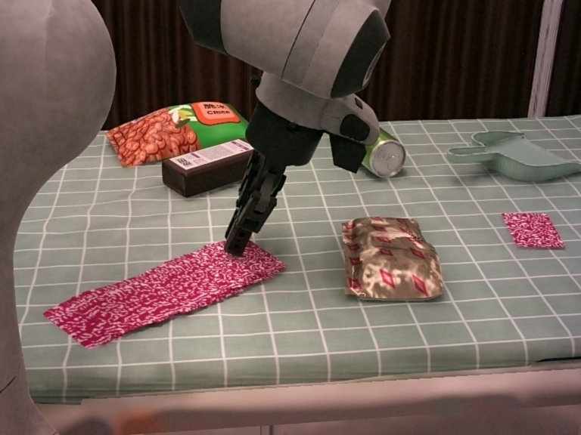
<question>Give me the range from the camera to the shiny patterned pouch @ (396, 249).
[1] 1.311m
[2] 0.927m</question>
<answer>2</answer>
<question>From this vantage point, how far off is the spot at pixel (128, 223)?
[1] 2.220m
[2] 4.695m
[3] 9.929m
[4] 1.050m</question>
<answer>4</answer>
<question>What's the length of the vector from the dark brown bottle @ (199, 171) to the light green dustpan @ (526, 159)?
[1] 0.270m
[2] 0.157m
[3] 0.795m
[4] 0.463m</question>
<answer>4</answer>
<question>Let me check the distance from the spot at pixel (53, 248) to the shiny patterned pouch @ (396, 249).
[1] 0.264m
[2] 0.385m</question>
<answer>2</answer>
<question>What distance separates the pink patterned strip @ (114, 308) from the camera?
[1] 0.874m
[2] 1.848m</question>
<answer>1</answer>
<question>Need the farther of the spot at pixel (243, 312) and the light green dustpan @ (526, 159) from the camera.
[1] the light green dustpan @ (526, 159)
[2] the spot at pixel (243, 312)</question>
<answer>1</answer>
